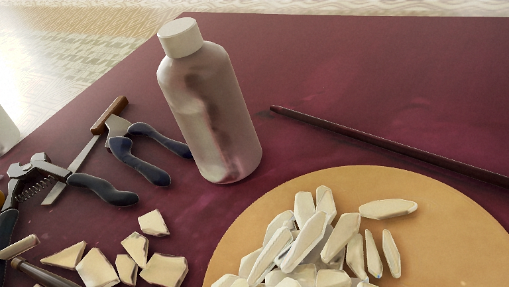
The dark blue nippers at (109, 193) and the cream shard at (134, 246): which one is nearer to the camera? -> cream shard
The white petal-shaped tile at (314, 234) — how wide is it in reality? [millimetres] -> 13
